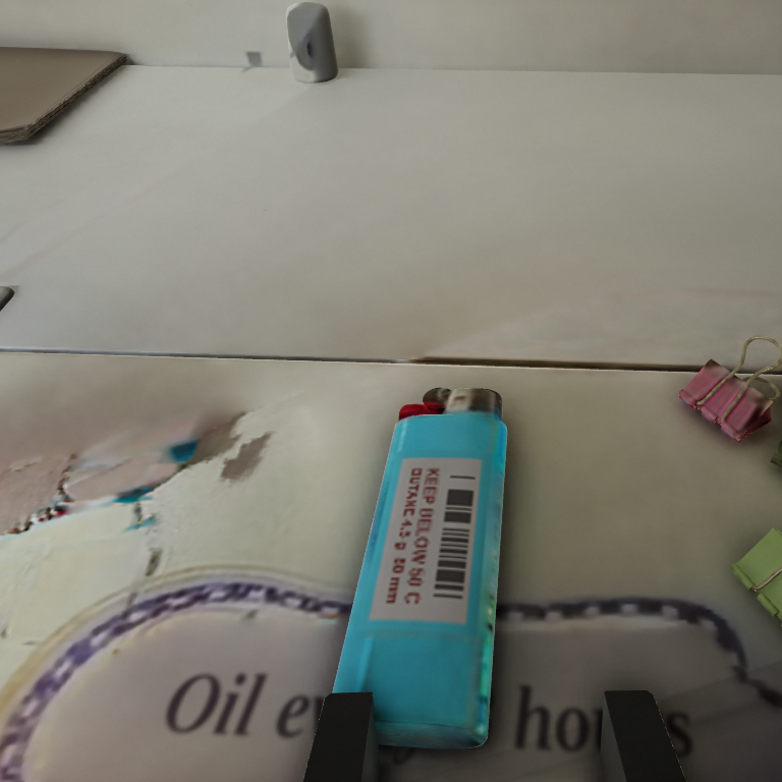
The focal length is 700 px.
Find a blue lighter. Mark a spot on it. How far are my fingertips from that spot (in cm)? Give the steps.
Where the fingertips would meet: at (489, 738), depth ≈ 11.0 cm
Blue lighter: at (390, 635), depth ≈ 11.9 cm
Forward = object depth − fingertip depth = 11.9 − 11.0 = 0.9 cm
Right of the fingertips ≈ -1.6 cm
Down from the fingertips ≈ -1.3 cm
Straight-line distance = √(forward² + right² + down²) = √(0.9² + (-1.6)² + (-1.3)²) = 2.2 cm
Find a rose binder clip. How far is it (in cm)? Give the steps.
Location: (746, 409)
Edge pixels: (710, 421), (781, 346)
Apparent span = √((781 − 710)² + (421 − 346)²) = 103 px
Actual span ≈ 2.4 cm
Distance = focal length × actual span ÷ apparent span = 700 × 2.4 ÷ 103 = 16.3 cm
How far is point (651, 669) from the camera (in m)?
0.126
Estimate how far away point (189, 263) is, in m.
0.228
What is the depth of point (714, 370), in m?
0.172
